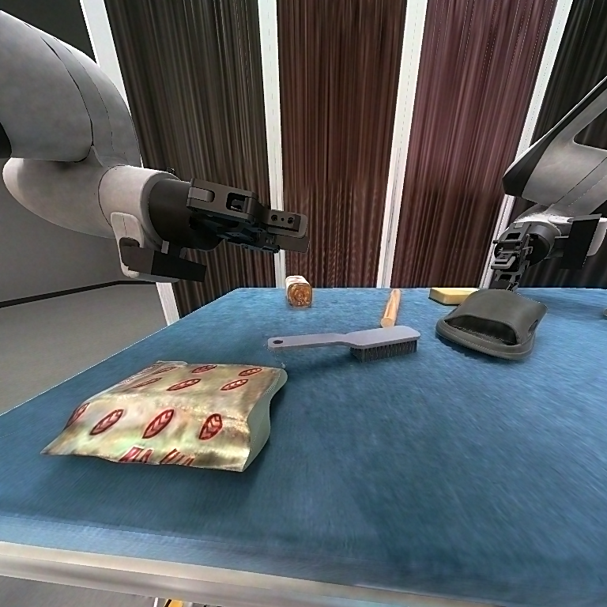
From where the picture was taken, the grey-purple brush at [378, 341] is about twenty-four centimetres away.
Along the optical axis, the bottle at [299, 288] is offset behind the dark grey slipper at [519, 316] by eighteen centimetres.
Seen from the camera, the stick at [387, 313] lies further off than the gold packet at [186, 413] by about twenty-two centimetres.
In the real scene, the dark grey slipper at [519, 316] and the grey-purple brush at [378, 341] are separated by twenty-one centimetres, point to point.
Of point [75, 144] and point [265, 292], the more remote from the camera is point [265, 292].
